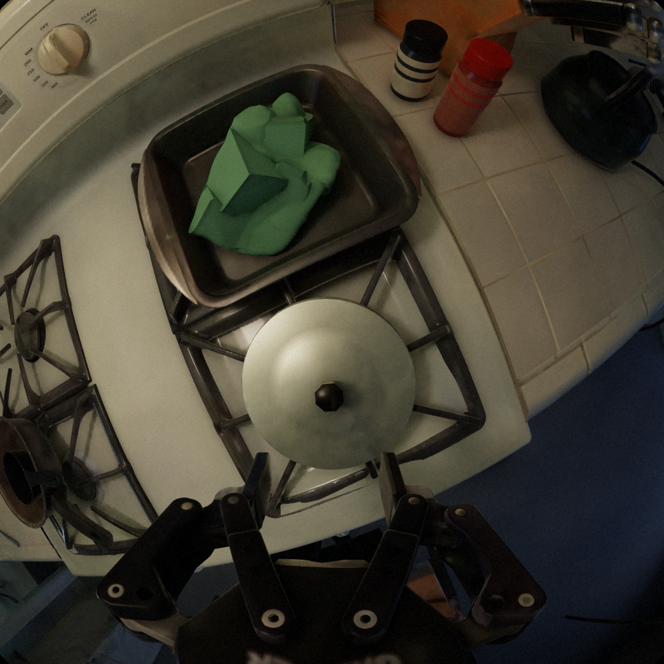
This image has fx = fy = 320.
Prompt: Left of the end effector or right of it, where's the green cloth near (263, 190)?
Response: Left.

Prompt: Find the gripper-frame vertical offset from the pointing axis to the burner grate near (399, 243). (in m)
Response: Up 0.123 meters.

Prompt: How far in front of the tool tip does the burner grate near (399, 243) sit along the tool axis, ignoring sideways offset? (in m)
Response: 0.174 meters.

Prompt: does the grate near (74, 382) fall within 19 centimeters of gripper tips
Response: No.

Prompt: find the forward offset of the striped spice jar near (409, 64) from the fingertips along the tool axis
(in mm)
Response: 150 millimeters.

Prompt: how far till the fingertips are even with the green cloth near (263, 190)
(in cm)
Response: 10.9 centimeters.

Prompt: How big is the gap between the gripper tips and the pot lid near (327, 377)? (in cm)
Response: 10.9 centimeters.

